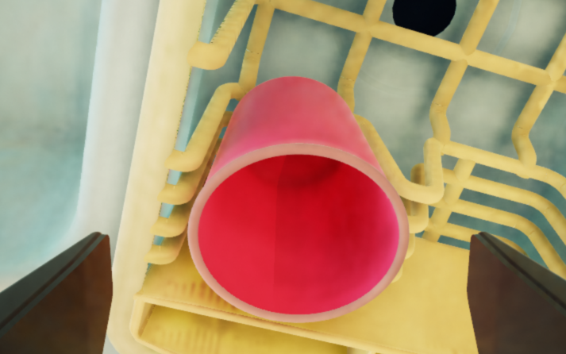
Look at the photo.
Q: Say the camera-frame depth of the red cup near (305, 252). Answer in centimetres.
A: Depth: 13.7 centimetres.
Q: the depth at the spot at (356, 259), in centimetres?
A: Approximately 12.8 centimetres.
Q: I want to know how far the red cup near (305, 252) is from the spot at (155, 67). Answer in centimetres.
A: 5.9 centimetres or so.
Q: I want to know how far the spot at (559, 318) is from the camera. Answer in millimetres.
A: 70 millimetres from the camera.
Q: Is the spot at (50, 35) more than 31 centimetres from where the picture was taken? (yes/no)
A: No
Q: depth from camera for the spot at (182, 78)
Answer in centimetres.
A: The spot at (182, 78) sits about 10.3 centimetres away.
